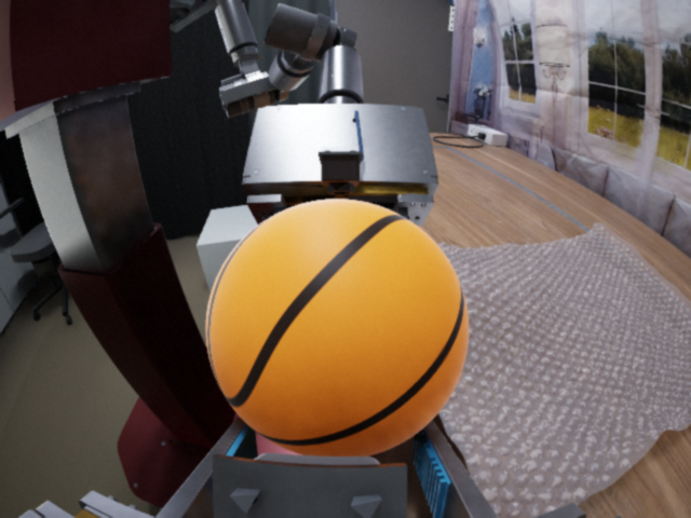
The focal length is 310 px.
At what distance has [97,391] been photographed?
957 mm

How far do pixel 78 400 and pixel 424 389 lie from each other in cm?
156.8

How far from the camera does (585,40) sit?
0.42 meters

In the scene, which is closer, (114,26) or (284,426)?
(284,426)

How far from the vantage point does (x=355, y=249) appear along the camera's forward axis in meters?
0.10

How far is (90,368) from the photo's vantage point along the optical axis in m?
1.04

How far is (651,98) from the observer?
1.131 feet

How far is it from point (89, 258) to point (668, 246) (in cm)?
97.4

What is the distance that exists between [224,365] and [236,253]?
1.64 inches

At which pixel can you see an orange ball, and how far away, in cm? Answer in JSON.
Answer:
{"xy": [325, 370], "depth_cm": 8.2}

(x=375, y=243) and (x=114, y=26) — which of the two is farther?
(x=114, y=26)

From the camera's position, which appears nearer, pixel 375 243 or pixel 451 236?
pixel 375 243

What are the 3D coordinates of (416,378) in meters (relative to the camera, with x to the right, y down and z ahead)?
(0.022, 0.037, 0.088)

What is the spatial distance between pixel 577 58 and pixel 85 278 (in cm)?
104.4

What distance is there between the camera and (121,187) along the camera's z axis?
310 mm

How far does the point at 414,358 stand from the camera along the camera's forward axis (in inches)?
3.44

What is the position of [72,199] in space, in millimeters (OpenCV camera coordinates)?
(-309, -68, 245)

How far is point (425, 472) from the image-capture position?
0.10 m
